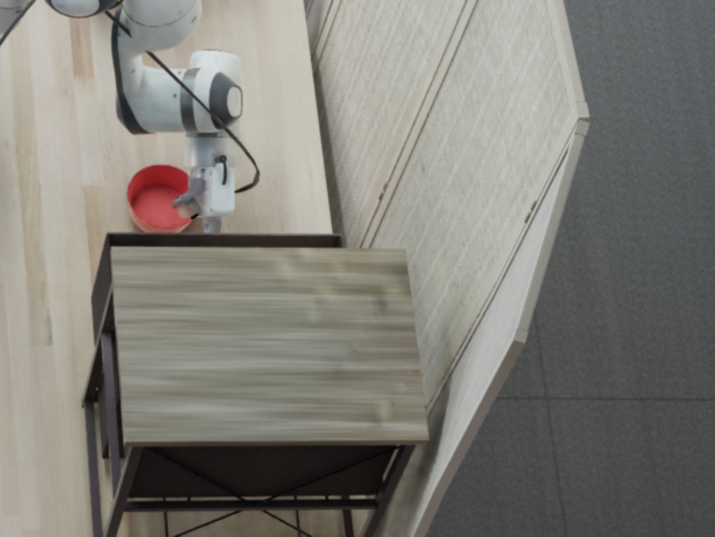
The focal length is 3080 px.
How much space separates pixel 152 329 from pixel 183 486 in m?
0.245

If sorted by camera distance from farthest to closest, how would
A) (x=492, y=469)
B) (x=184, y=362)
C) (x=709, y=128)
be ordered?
(x=709, y=128) > (x=492, y=469) > (x=184, y=362)

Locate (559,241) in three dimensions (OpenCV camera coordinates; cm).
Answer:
(39.1, -5.3, 595.0)

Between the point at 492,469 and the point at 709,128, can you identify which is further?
the point at 709,128

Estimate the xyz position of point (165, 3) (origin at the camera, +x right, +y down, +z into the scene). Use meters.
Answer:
(-0.271, -0.373, 4.340)

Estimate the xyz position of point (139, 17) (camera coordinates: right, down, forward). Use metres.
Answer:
(-0.310, -0.357, 4.366)

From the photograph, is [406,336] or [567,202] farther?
[567,202]

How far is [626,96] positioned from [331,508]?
77.13 inches

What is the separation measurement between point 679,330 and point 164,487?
1.822 meters

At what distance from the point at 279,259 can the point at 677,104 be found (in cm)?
201.2

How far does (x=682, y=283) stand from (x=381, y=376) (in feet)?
5.899

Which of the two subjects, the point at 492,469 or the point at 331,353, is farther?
the point at 492,469

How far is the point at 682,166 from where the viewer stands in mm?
6097

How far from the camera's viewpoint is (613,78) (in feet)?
20.237

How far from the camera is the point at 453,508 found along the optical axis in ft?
18.425

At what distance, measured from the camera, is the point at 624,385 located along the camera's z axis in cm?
582.0

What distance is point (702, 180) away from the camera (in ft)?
19.979

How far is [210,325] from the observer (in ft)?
13.964

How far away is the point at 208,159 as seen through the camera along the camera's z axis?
15.286 ft

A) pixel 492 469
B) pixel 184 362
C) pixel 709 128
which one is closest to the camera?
pixel 184 362

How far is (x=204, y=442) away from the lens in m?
4.167

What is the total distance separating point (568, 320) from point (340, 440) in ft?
5.634

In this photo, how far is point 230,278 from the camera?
14.103ft
